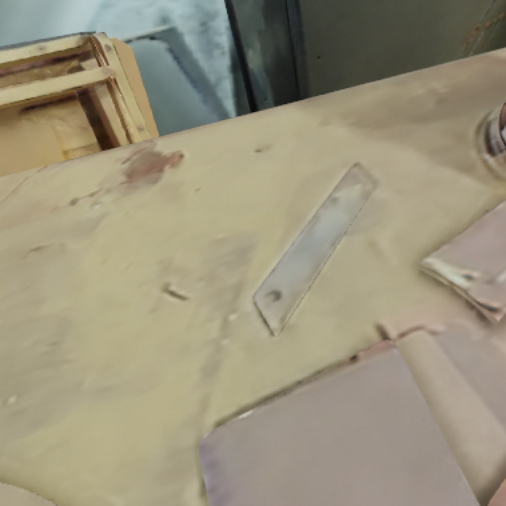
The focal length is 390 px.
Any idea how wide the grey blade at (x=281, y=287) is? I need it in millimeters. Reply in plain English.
Maybe 19 mm.
